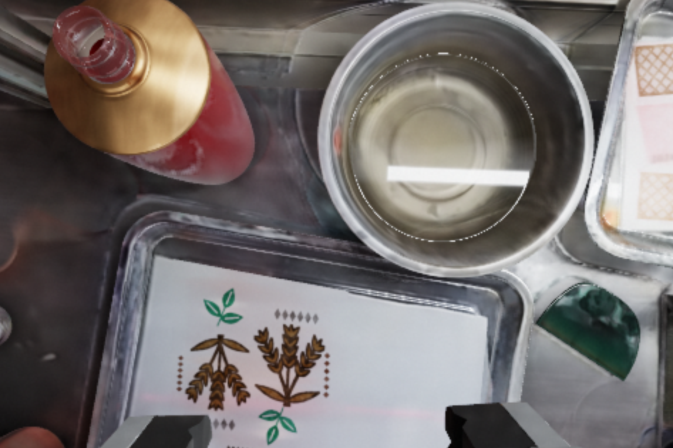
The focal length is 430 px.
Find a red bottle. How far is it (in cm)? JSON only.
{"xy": [111, 84], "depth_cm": 18.5}
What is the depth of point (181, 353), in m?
0.37
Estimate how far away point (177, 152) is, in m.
0.22
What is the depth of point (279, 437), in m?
0.37
